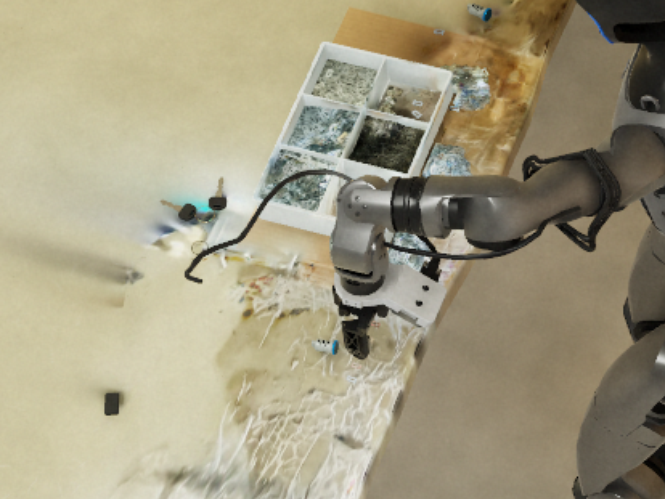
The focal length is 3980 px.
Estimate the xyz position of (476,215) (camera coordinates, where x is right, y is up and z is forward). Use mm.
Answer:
(150, 35, 4170)

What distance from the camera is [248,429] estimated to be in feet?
14.37

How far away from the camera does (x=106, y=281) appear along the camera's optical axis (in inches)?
177.59

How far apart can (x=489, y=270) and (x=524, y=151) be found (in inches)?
8.21

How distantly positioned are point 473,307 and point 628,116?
1166 millimetres

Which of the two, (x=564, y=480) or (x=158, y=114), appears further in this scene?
(x=564, y=480)

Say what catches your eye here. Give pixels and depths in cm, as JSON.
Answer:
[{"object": "wafers", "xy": [320, 140], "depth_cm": 456.4}, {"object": "white compartment tray", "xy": [415, 76], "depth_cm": 461.4}]

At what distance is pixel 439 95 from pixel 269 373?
0.42m

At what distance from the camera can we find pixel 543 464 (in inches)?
209.22

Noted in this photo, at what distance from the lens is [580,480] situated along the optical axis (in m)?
4.86

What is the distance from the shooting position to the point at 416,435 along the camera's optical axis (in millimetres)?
5333

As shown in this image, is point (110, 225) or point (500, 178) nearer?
point (500, 178)

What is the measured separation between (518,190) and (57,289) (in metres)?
0.62

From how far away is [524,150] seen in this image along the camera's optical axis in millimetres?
5600

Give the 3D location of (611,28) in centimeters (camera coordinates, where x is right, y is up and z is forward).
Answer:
(29.6, 23.5, 423.5)

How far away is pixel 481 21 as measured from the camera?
184.23 inches

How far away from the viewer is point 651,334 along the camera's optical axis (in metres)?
4.64

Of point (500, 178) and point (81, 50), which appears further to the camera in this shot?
point (81, 50)
